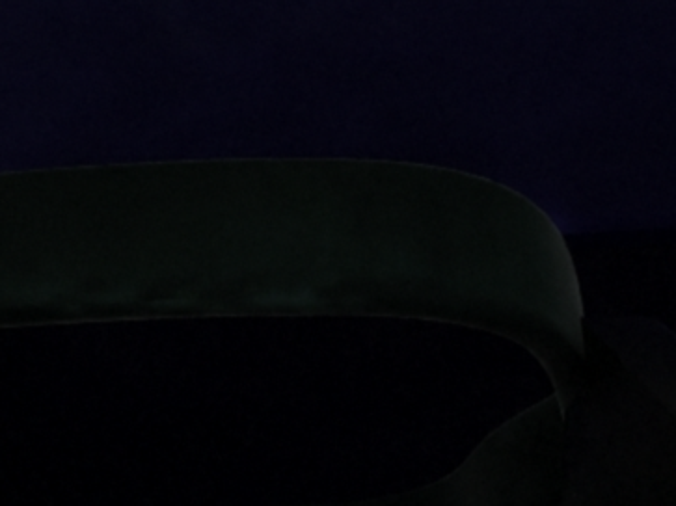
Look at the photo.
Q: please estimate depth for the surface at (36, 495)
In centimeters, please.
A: About 30.5 centimeters.
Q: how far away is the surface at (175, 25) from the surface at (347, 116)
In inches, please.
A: Approximately 1.6 inches.
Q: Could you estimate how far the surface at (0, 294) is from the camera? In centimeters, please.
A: It's about 10.6 centimeters away.
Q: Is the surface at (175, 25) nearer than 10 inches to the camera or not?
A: Yes
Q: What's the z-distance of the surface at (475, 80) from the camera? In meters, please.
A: That's 0.200 meters.
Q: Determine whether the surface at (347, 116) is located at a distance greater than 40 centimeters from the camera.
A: No
